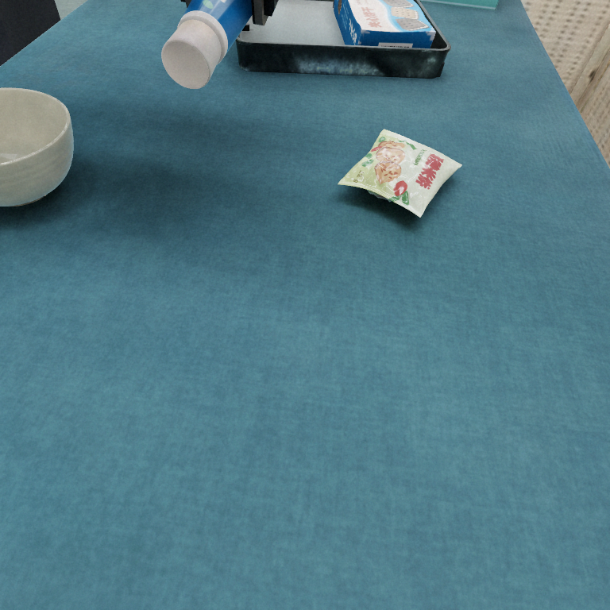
Q1. Is point (270,25) less than 1000 millimeters from the camera? True or false?
A1. true

Q2. Is the snack bag at (408,184) less than 690 millimeters from the camera? True or false?
A2. true

Q3. Is point (577,249) less than 700 millimeters from the camera? True or false?
A3. true

Q4. Is point (86,378) less than 600 millimeters from the camera? True or false?
A4. true

Q5. Is point (199,445) less than 100 millimeters from the camera? True or false?
A5. false

Q6. Is point (418,384) less than 140 millimeters from the camera? True or false?
A6. false

Q7. Depth difference? point (103,369) vs. point (128,498).
A7. 46 millimeters

Q8. Q: distance between the snack bag at (408,184) and point (199,445)?
A8. 275 millimeters

